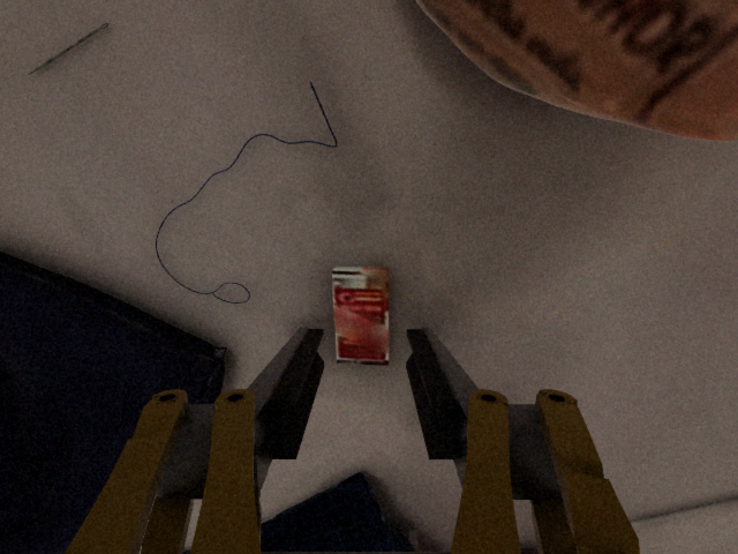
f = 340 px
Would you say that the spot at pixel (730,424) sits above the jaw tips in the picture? Nope.
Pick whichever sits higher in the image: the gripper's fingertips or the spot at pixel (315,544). The gripper's fingertips.
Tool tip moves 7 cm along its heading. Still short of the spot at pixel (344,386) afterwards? Nope.
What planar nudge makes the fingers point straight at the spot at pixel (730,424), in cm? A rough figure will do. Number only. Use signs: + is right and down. (24, 7)
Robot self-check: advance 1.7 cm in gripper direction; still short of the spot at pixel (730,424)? Yep.
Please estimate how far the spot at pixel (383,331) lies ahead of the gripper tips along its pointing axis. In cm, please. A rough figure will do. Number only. 1
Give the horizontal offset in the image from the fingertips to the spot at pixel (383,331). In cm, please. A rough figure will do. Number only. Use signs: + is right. 1
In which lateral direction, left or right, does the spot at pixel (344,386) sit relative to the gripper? left
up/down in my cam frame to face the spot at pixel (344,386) down
